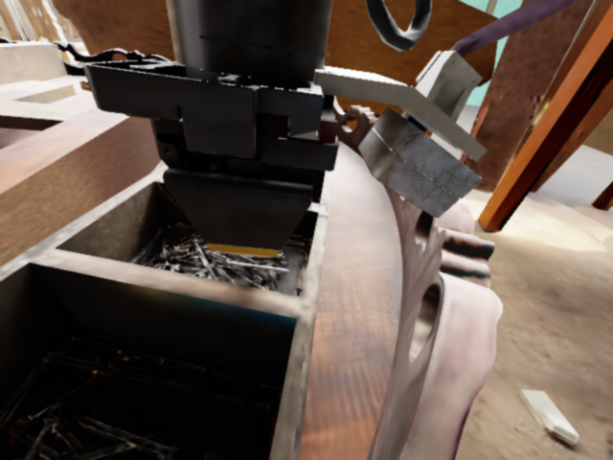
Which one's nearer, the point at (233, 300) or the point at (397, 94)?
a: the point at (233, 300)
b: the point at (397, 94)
b

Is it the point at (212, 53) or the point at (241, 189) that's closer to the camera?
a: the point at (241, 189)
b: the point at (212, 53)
b

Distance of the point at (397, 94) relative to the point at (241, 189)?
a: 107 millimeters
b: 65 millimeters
b

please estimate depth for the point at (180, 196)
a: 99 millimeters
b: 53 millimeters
a

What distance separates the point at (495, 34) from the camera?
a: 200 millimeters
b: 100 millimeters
b

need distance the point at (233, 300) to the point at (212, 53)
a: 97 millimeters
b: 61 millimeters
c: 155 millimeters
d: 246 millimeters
a

